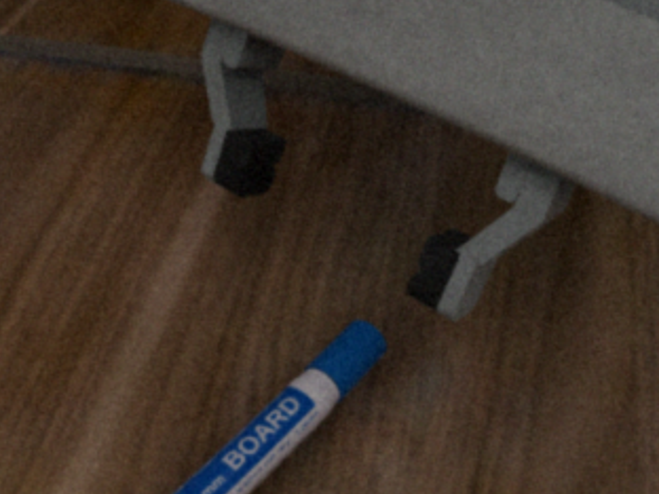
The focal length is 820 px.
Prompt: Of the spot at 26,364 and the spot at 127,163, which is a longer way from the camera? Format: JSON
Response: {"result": "spot at 127,163"}

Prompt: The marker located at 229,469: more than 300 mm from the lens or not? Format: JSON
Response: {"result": false}

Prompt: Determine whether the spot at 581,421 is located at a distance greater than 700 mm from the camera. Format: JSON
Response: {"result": false}

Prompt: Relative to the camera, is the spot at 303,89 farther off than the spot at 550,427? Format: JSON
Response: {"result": true}

